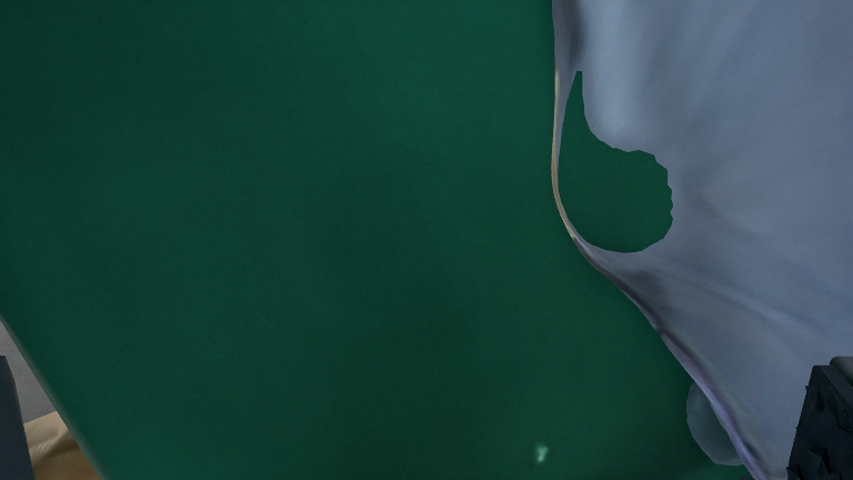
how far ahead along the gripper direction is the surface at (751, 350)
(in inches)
4.1 inches
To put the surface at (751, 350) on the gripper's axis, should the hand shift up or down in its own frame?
down
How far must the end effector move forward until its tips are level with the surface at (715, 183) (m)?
0.123 meters
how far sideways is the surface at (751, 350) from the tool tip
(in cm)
right 8.9 centimeters
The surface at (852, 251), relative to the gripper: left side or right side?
right
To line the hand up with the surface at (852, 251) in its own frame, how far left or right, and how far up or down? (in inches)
right 4.7 inches, down 1.2 inches
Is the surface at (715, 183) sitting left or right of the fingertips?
right
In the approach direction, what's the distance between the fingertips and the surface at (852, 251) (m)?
0.119 meters
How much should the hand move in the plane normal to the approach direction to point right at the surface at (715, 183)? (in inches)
right 3.2 inches, down 0.5 inches
